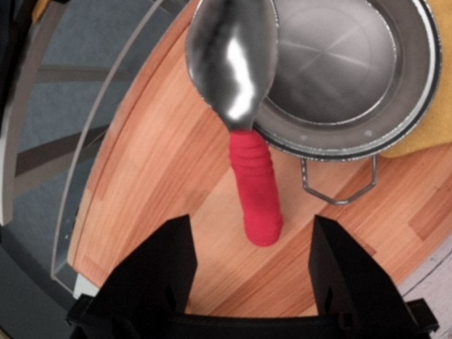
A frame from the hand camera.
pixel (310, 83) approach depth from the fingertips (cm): 5.1
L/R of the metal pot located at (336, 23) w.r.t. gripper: right
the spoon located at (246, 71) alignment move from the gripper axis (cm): 0.2 to the left, 6.2 up
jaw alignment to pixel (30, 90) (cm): 20.0 to the left, 8.4 up
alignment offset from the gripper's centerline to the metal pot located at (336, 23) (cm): 4.2 to the right, 9.4 up
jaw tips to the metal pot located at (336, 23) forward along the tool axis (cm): 4.8
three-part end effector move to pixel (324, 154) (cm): 3.1 to the right, 2.9 up, 2.3 forward
